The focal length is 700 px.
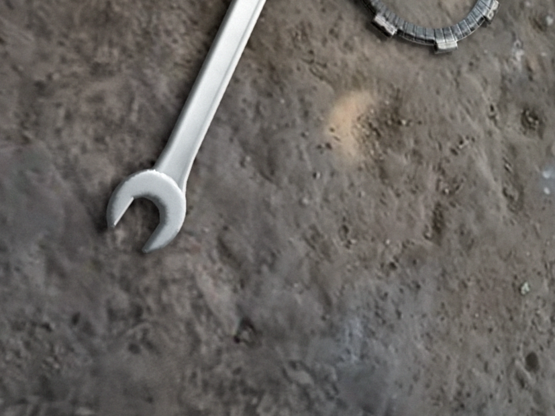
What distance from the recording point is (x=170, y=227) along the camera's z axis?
0.348 metres

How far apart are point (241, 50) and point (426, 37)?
0.123 m

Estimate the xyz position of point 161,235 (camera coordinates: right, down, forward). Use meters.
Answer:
(-0.058, 0.014, 0.345)

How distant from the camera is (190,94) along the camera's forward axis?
1.175 feet

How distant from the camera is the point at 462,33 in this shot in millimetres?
438

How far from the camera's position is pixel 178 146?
0.353 meters

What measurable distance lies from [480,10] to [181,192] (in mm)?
230

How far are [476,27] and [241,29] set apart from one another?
160 mm

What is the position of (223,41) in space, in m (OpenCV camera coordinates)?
(-0.029, -0.088, 0.367)

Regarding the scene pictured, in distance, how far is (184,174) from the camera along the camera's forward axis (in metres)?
0.353

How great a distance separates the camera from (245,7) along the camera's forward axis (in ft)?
1.231

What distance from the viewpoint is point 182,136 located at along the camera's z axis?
35.4cm

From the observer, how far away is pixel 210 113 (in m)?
0.362

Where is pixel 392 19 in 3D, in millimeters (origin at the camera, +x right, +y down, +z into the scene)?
(67, -112, 416)

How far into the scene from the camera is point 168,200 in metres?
0.347
